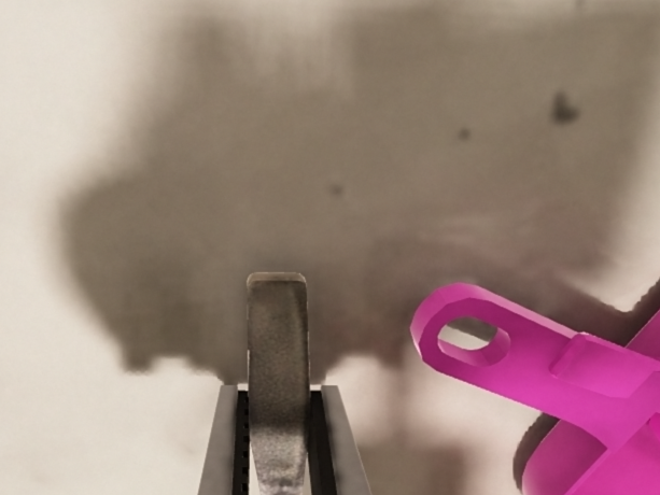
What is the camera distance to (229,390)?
129mm

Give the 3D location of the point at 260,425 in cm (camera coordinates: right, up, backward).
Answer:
(-1.9, -4.6, -13.2)

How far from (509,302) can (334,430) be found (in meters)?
0.054

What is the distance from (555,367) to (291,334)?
0.066 m

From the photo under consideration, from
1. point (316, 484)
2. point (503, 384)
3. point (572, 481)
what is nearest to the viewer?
point (316, 484)

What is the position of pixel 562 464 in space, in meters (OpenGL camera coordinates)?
(0.067, -0.064, -0.166)

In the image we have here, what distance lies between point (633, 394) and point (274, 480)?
0.316 ft

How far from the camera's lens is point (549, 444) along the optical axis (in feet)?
0.572

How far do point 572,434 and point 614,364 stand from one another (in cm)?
4.1

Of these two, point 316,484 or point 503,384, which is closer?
point 316,484

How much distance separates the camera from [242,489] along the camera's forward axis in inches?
4.19

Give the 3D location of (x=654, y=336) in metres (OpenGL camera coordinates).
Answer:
(0.089, -0.025, -0.158)

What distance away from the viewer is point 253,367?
0.406 feet

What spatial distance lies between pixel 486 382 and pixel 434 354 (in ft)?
0.055

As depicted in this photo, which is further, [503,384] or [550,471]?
[550,471]

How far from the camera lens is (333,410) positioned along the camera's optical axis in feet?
0.413

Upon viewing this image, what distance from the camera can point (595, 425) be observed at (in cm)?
15.0

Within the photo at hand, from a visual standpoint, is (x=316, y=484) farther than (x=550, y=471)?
No

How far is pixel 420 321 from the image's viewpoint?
0.131 metres

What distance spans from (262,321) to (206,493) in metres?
0.037

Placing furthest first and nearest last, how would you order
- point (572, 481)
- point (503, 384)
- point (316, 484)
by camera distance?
1. point (572, 481)
2. point (503, 384)
3. point (316, 484)

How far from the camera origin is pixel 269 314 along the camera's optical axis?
0.118m

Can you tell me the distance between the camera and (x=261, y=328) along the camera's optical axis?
119 mm
